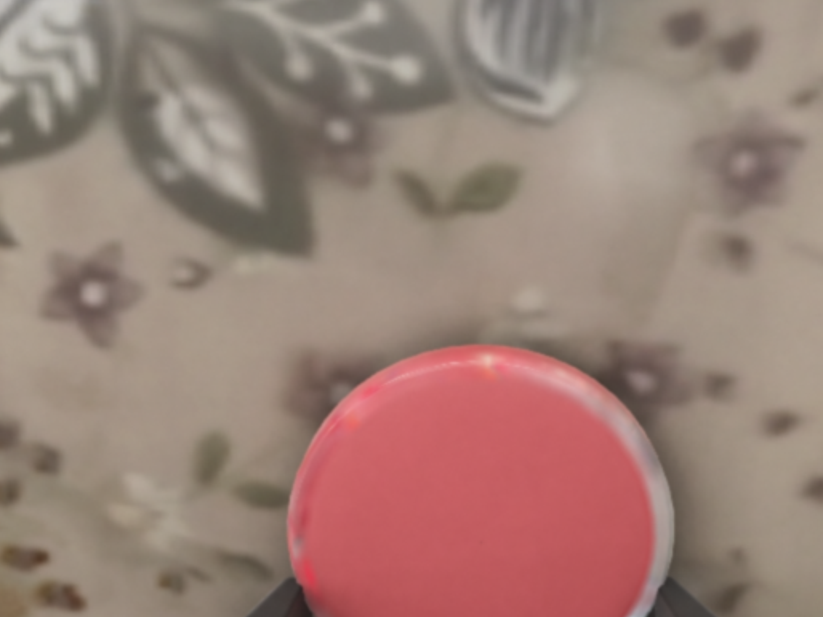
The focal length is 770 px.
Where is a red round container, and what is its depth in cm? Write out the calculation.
Location: (540, 512)
Endpoints: (291, 492), (670, 492)
Size in pixels = 670 − 291 = 379 px
Physical size ≈ 4.5 cm
Distance = focal length × physical size ÷ size in pixels = 770 × 4.5 ÷ 379 = 9.1 cm
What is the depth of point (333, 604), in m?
0.10
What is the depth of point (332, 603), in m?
0.10
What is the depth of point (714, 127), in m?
0.09
